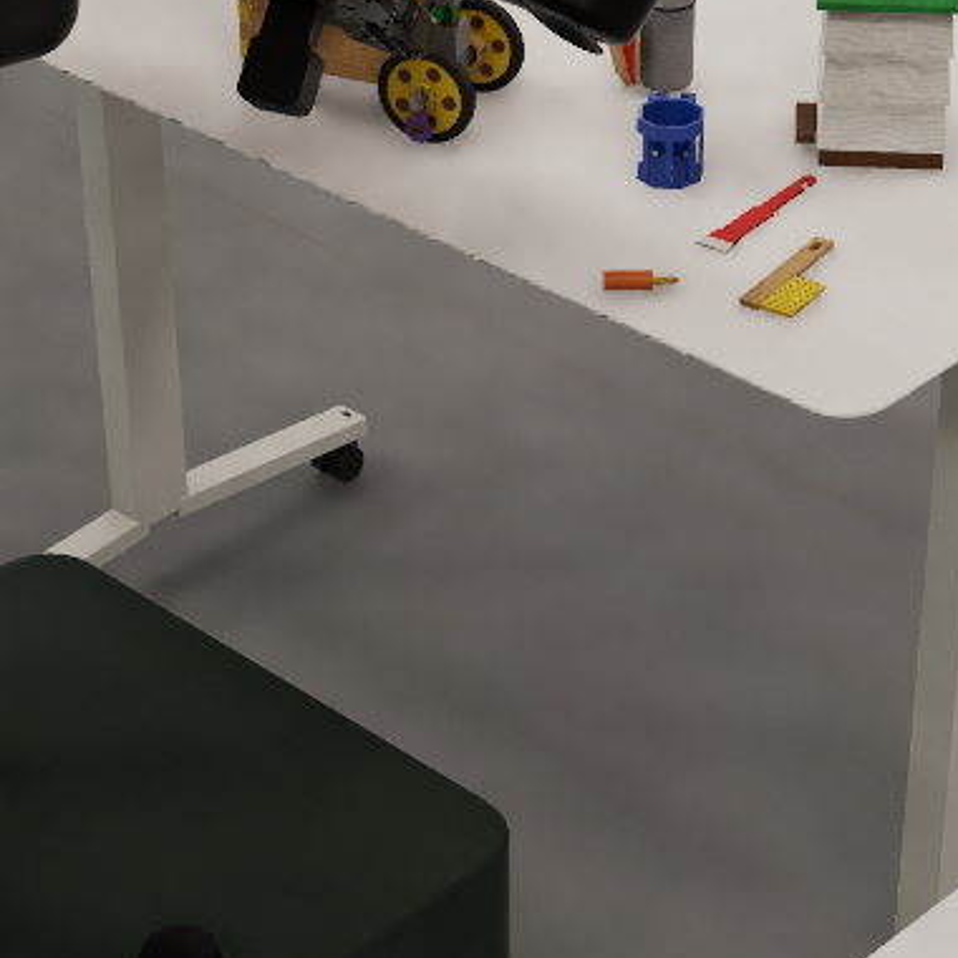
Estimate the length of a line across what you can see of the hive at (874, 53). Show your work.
Physical span ~ 10.0 cm
Opposite edges: (819, 47), (950, 63)
Apparent span = sqrt((950 - 819)**2 + (63 - 47)**2) = 132 px
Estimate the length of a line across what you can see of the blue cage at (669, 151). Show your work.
Physical span ~ 7.4 cm
Opposite edges: (669, 95), (669, 189)
Apparent span = 189 - 95 = 94 px
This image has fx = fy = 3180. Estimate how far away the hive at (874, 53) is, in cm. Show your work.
Distance = focal length * physical span / apparent span = 3180 * 10.0 / 132 = 240.9 cm
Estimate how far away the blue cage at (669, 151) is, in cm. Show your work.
Distance = focal length * physical span / apparent span = 3180 * 7.4 / 94 = 250.3 cm
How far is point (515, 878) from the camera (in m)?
2.964
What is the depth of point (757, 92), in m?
2.559
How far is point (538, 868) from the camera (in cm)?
297.7
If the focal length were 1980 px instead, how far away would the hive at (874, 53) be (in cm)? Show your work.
Distance = focal length * physical span / apparent span = 1980 * 10.0 / 132 = 150.0 cm
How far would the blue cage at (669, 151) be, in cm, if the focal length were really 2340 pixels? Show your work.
Distance = focal length * physical span / apparent span = 2340 * 7.4 / 94 = 184.2 cm
